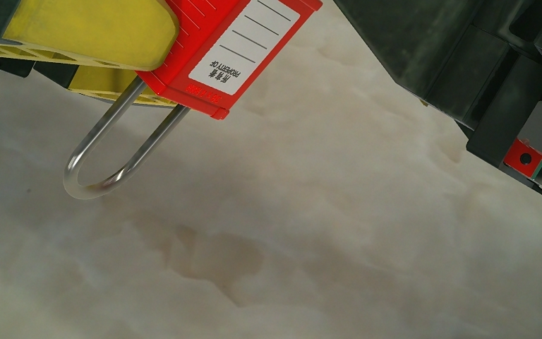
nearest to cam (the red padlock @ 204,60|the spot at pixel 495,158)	spot at pixel 495,158
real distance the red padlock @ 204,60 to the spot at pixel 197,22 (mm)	11
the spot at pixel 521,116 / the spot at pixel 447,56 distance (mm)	22
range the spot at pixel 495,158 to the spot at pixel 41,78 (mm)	309
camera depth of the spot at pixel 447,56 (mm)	241
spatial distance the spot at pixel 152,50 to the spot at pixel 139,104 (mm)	81
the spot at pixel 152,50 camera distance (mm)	280
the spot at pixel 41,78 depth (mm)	497
